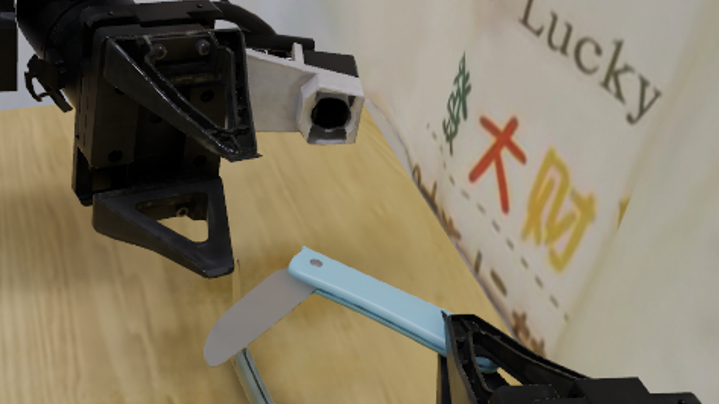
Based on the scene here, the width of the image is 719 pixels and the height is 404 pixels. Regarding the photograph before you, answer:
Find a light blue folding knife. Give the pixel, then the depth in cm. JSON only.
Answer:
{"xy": [224, 340], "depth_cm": 35.8}

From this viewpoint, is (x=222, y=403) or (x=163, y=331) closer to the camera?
(x=222, y=403)

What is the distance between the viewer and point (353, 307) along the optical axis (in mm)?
397

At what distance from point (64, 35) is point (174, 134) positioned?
0.074m

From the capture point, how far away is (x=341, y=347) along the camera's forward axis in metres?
0.606

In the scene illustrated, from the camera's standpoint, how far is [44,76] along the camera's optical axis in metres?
0.490

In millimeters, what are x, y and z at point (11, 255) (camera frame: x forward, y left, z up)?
(660, 221, -33)

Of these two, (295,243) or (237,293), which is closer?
(237,293)

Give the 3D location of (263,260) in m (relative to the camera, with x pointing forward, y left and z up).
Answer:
(0.665, 0.062, -0.037)

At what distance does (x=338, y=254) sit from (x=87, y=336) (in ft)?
0.540

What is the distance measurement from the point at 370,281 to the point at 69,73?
0.622 feet

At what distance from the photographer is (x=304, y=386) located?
1.907 ft

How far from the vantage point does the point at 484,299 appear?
643mm

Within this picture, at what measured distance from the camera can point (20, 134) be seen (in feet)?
2.522

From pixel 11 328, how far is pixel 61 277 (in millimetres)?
49

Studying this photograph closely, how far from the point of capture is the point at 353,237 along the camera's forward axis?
27.06 inches

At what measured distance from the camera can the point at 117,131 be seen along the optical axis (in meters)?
0.462

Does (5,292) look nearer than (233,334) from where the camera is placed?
No
